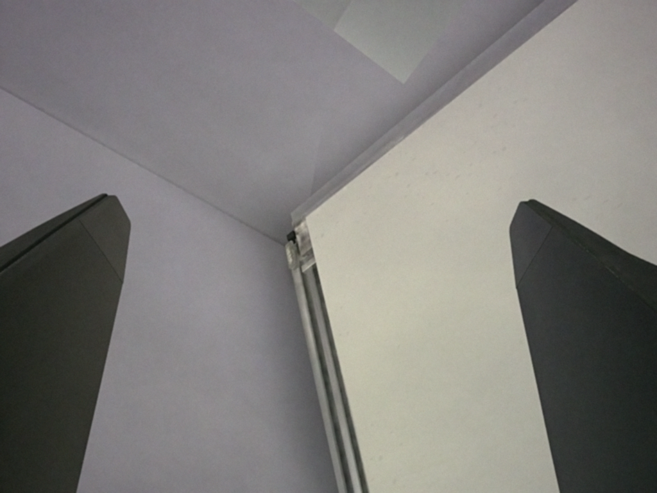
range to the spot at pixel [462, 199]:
0.749 m
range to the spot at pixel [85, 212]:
0.137 m
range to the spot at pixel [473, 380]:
0.654 m
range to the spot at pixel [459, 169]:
0.770 m
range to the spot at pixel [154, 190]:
0.832 m
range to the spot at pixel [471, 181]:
0.751 m
